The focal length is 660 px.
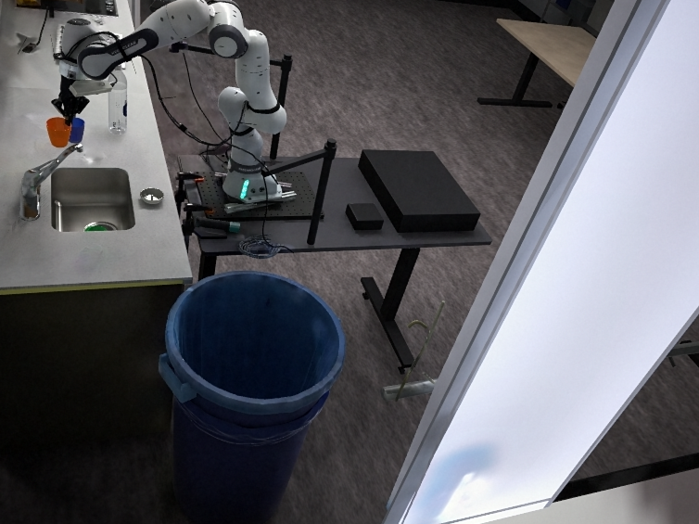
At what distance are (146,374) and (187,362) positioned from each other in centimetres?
26.4

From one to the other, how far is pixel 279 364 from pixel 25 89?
160.7cm

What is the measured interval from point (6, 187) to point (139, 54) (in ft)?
2.38

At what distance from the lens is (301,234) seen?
245.7 cm

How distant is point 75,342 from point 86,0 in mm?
2265

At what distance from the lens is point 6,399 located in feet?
7.42

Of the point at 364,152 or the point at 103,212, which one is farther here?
the point at 364,152

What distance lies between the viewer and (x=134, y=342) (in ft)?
7.49

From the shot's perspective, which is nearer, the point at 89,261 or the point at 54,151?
the point at 89,261

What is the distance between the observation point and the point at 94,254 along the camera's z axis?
2.10 metres

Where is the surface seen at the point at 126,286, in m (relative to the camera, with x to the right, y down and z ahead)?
(-0.702, 0.076, 2.064)

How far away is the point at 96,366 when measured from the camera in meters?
2.30

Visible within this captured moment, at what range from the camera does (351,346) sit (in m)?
3.27

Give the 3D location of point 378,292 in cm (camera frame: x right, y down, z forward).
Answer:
(15.4, 16.2, 346.8)

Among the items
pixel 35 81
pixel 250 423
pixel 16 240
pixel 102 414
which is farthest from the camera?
pixel 35 81

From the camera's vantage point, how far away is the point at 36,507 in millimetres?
2326

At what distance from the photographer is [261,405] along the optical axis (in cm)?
183.2
